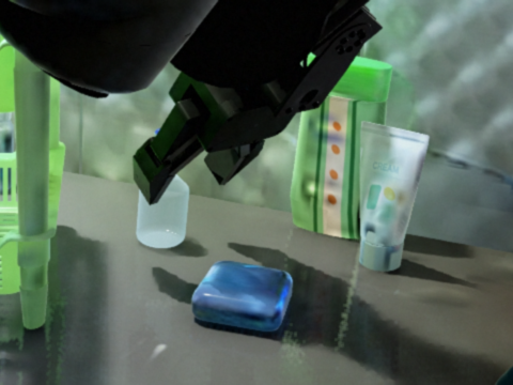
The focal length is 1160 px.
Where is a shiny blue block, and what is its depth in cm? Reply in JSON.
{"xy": [235, 291], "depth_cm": 83.4}
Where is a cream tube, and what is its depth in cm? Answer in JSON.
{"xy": [397, 169], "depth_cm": 90.4}
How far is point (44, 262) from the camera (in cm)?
80.0
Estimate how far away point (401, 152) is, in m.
0.900
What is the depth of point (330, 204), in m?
0.976
